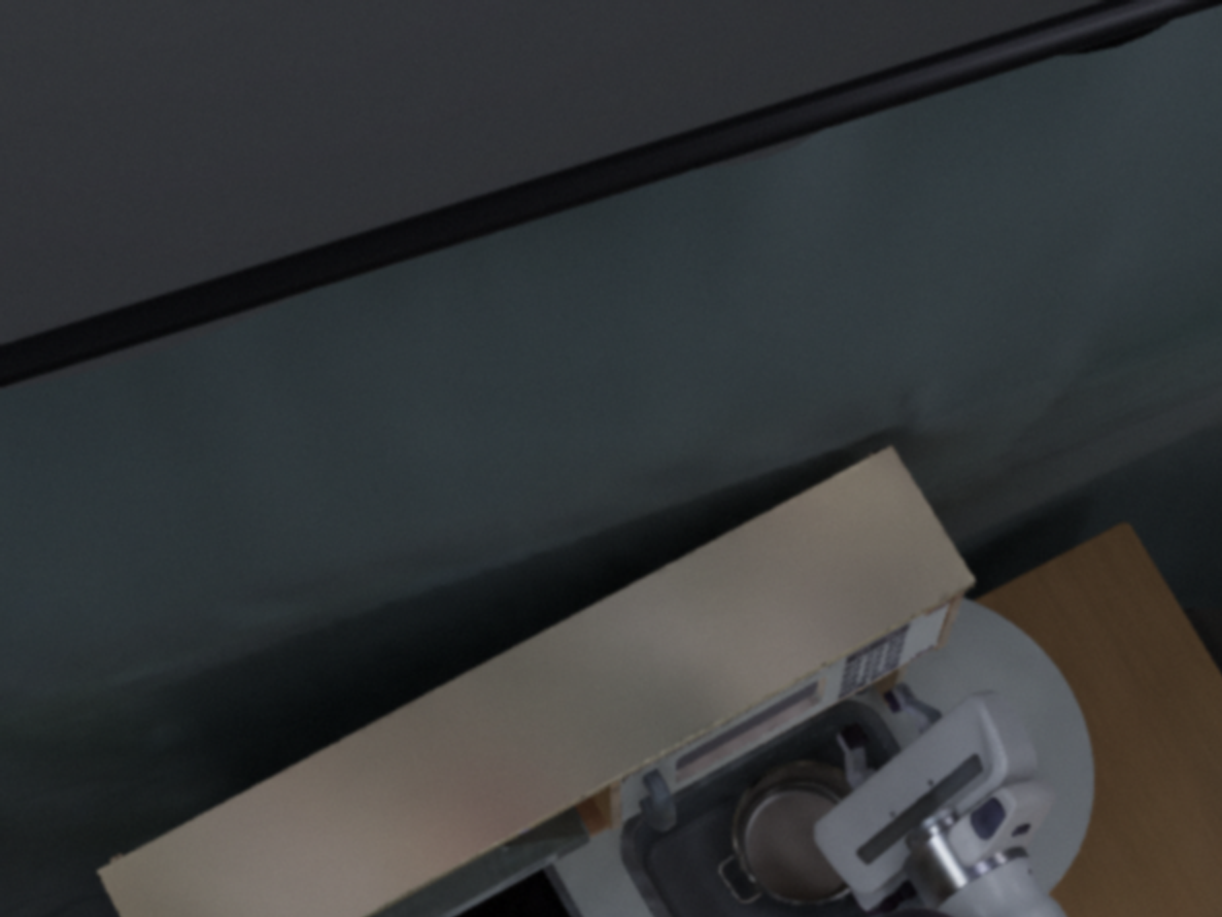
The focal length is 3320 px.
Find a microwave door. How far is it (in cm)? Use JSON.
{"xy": [652, 790], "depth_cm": 233.0}
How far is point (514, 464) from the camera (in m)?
2.178
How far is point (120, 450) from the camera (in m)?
1.890
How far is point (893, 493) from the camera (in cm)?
237.3
